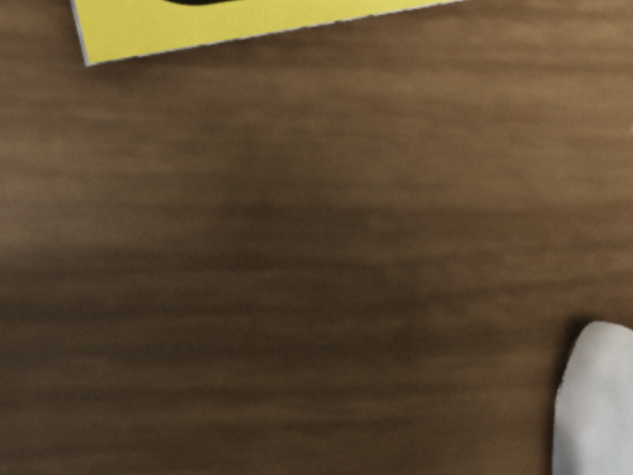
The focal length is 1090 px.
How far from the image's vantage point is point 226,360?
0.157m

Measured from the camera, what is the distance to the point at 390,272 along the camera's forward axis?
0.168m

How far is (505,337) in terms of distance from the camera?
0.579 ft

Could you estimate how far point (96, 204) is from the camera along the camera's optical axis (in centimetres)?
15.0

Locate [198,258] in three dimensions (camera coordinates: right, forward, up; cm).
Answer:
(-1.7, 15.6, -0.3)

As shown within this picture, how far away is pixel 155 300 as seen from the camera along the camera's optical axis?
0.153m

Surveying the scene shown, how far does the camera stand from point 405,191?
16.9cm

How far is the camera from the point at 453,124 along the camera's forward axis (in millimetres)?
172

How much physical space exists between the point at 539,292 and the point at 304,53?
5.5 cm

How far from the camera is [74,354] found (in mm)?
149

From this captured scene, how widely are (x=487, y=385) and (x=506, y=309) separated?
13mm

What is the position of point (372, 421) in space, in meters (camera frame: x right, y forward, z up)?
(0.009, 0.167, -0.029)

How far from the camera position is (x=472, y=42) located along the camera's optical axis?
0.569 feet

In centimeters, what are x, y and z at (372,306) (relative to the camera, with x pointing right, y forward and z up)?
(0.9, 16.7, -1.1)
